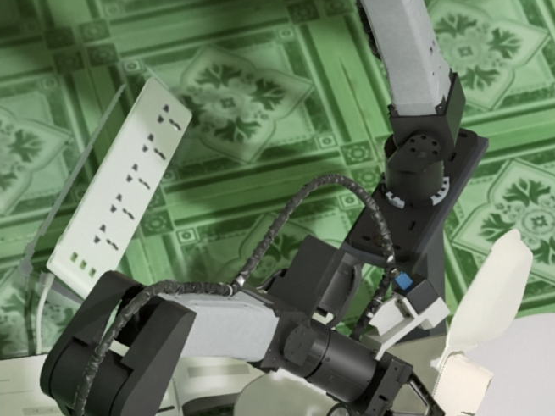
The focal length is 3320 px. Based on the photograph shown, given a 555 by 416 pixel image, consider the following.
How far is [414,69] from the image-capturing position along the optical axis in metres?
3.405

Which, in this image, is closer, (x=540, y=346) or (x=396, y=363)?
(x=396, y=363)

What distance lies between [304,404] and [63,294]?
0.561 meters

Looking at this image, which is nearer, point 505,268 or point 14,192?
point 505,268

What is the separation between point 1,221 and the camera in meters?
3.953

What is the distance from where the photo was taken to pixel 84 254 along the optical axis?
3.850 m

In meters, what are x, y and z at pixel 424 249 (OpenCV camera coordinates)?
(0.156, 0.044, 3.516)

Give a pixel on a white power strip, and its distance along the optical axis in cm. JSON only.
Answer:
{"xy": [140, 143], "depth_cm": 397.1}

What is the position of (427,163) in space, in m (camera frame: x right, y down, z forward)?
(0.157, -0.046, 3.475)

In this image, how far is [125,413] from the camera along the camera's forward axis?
287.7 cm

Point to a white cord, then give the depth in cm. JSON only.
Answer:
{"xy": [41, 303], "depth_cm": 382.1}

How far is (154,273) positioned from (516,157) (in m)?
0.462

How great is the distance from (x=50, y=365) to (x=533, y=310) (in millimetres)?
1029

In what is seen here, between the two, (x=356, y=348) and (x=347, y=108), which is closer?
(x=356, y=348)

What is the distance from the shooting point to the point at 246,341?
9.996 feet

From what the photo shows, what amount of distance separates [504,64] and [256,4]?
0.332 m

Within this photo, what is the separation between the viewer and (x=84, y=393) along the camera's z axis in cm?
285.0

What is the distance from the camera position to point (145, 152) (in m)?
3.968

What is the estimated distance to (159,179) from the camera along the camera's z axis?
3959mm
